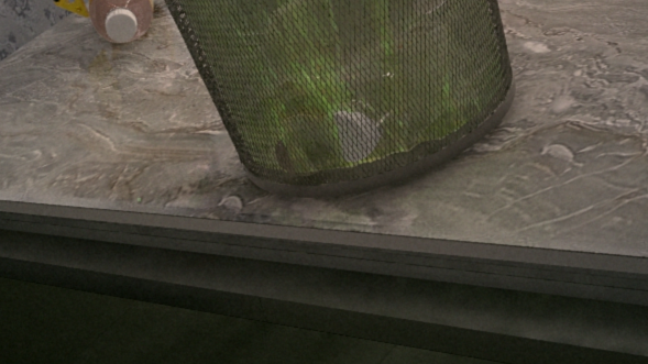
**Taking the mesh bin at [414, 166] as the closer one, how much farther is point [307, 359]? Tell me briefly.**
The depth of point [307, 359] exceeds that of the mesh bin at [414, 166] by 125.6 cm.

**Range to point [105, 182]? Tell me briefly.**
In this image, the depth of point [105, 182] is roughly 111.3 cm.

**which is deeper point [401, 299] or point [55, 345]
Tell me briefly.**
Depth comparison of point [401, 299] and point [55, 345]: the farther is point [55, 345].

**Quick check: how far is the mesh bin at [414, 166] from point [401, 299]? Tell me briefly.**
The actual distance between the mesh bin at [414, 166] and point [401, 299] is close to 9.4 cm.

